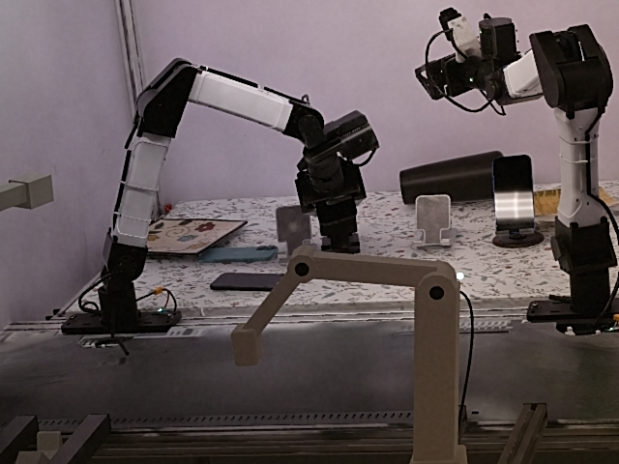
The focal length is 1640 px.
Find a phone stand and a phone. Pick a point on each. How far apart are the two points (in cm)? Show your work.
Phone stand: pixel (529, 236), depth ≈ 302.1 cm
Phone: pixel (512, 173), depth ≈ 300.2 cm
Gap in the image plane ≈ 12.0 cm
Depth gap = 302.1 − 300.2 = 1.9 cm
Straight-line distance = √(gap in the image plane² + depth gap²) = √(12.0² + 1.9²) = 12.1 cm
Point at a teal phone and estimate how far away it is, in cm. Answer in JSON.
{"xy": [223, 254], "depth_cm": 312.9}
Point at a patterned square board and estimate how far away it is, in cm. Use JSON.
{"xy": [168, 241], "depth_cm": 326.5}
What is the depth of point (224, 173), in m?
3.545
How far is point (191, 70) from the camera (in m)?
2.685
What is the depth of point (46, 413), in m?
2.462
